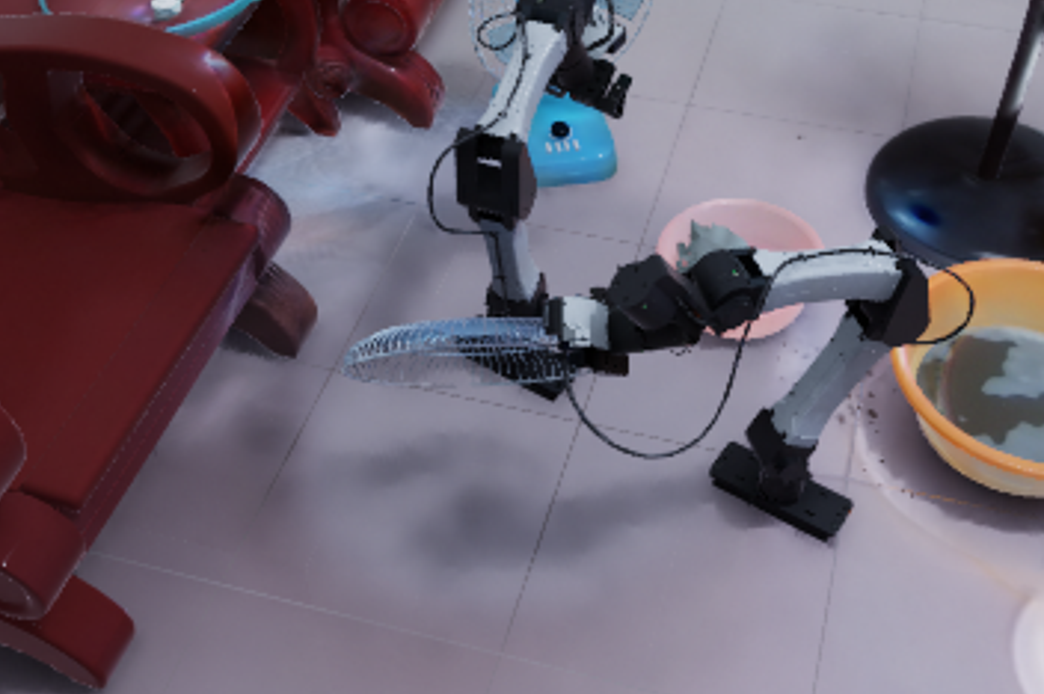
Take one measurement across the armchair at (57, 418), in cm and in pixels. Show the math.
True size ~ 85.2 cm
Opposite edges: (57, 15), (57, 670)
Size in the image = 670 - 15 = 655 px
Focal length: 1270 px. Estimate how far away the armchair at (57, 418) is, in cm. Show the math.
Distance from the camera = focal length * true size / size in the image = 1270 * 85.2 / 655 = 165.2 cm
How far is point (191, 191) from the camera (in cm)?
179.4
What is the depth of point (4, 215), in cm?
187.9
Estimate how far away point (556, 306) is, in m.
1.451
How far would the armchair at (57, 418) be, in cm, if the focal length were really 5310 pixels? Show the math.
Distance from the camera = focal length * true size / size in the image = 5310 * 85.2 / 655 = 690.7 cm
